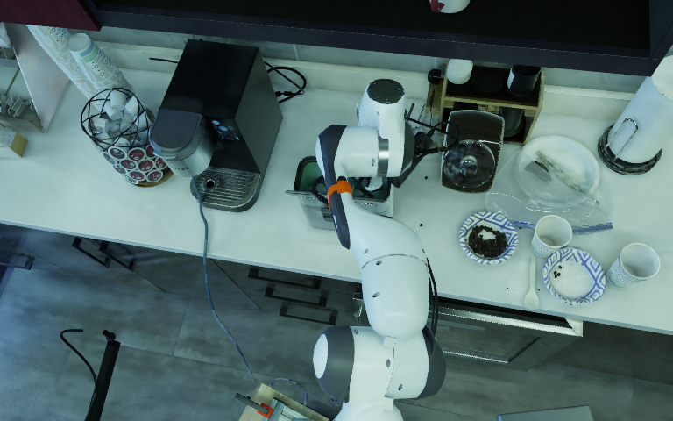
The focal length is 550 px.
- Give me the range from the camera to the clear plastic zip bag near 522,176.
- approx. 151 cm
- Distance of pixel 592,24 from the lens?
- approx. 96 cm
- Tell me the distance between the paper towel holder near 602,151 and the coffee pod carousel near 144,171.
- approx. 130 cm
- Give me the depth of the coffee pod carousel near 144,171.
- approx. 159 cm
